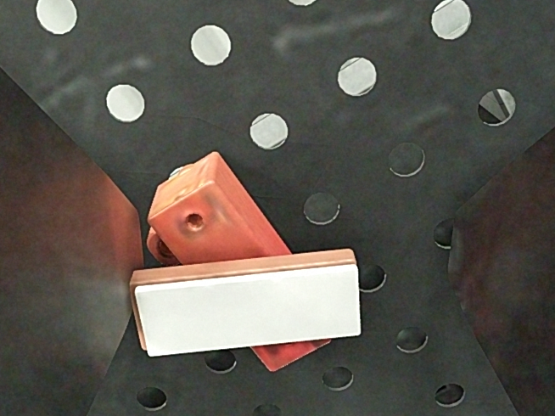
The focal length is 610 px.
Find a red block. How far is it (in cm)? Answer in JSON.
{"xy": [306, 279], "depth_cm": 8.4}
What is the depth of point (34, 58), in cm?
8.9
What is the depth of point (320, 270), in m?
0.084
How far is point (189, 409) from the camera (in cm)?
11.7
